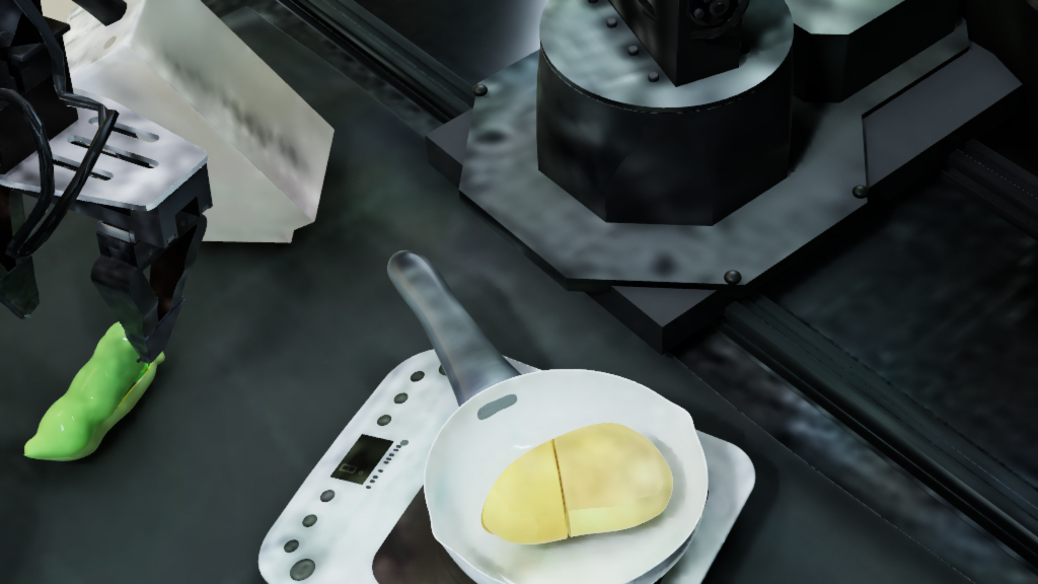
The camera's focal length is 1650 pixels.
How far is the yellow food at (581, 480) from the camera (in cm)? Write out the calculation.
True size ≈ 7.7 cm
Endpoints: (486, 497), (668, 466)
Size in pixels = √((668 - 486)² + (497 - 466)²) = 185 px
Depth = focal length · true size / size in pixels = 1650 · 7.7 / 185 = 68.7 cm
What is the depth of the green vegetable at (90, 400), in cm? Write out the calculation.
True size ≈ 2.9 cm
Endpoints: (69, 385), (118, 421)
Size in pixels = √((118 - 69)² + (421 - 385)²) = 61 px
Depth = focal length · true size / size in pixels = 1650 · 2.9 / 61 = 78.4 cm
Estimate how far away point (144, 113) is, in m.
0.809
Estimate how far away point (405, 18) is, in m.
1.003
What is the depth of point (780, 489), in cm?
74.9
